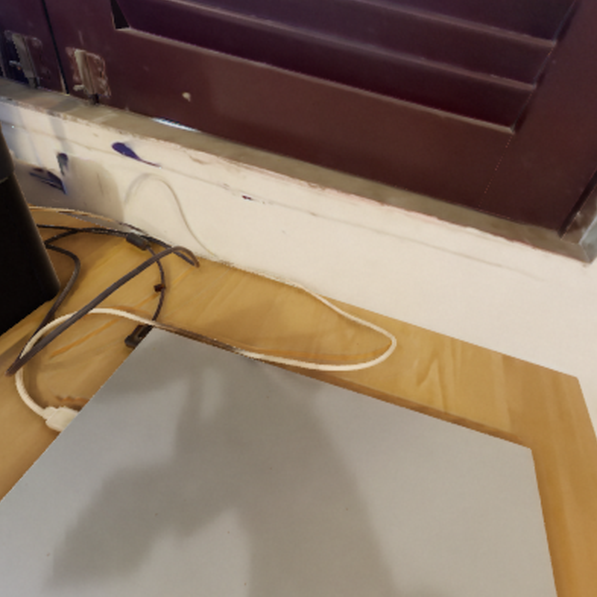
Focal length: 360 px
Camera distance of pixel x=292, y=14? about 29.8 cm
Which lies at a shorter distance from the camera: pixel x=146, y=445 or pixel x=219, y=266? pixel x=146, y=445
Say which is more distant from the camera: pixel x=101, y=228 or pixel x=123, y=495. pixel x=101, y=228
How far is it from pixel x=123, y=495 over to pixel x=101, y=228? about 32.5 cm
